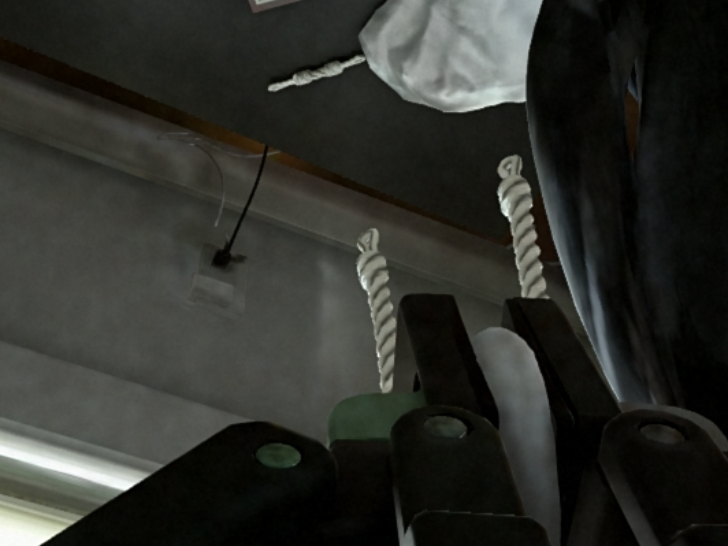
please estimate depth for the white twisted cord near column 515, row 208 57 cm
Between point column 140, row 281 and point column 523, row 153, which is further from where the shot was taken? Point column 140, row 281
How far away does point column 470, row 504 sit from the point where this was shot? 11 cm
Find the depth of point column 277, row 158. 208 cm
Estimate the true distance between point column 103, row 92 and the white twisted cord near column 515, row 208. 151 cm
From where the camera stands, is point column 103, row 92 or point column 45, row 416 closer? Point column 45, row 416
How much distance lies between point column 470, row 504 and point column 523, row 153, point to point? 141 cm
